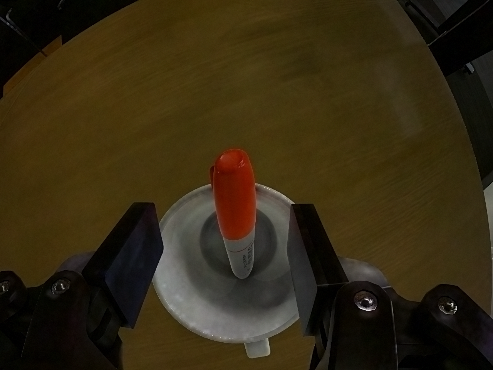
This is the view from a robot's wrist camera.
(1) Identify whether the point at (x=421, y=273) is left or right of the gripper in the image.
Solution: right
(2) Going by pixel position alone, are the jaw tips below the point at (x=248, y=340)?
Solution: no
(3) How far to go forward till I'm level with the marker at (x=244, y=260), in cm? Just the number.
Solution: 4.7
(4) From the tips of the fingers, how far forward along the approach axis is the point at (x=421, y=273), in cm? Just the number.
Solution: 7.8
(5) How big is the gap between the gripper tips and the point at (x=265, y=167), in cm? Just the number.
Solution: 13.3
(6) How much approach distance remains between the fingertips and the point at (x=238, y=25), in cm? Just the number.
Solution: 19.6
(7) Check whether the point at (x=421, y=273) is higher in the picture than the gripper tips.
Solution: no
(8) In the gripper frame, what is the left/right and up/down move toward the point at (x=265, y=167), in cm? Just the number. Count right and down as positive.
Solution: [2.6, 2.7]
